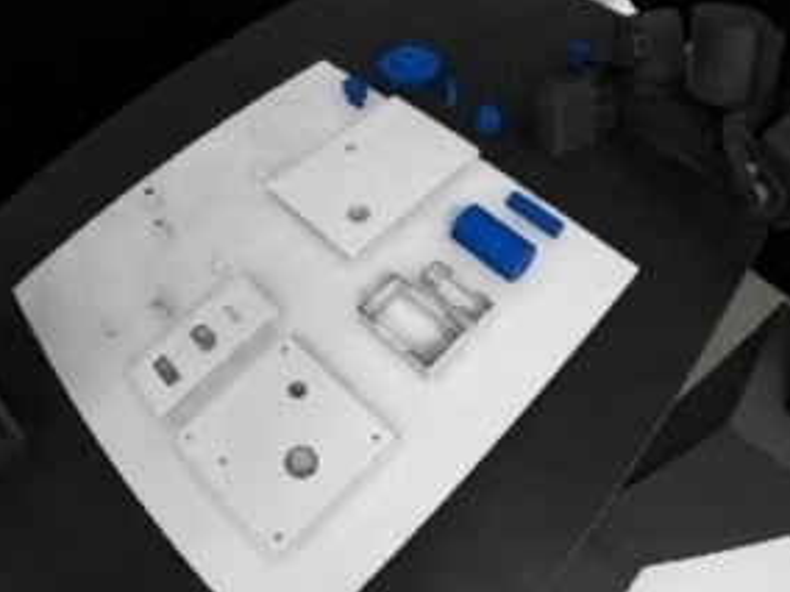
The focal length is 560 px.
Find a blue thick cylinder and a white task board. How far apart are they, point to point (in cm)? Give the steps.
Blue thick cylinder: at (490, 240), depth ≈ 40.4 cm
White task board: at (357, 329), depth ≈ 39.3 cm
Offset in the image plane ≈ 11.4 cm
Depth offset = 40.4 - 39.3 = 1.1 cm
Straight-line distance = √(offset in the image plane² + depth offset²) = √(11.4² + 1.1²) = 11.5 cm
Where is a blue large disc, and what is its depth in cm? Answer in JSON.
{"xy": [401, 62], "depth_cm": 53.0}
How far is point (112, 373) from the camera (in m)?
0.354
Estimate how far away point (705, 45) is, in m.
0.336
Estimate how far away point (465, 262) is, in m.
0.429
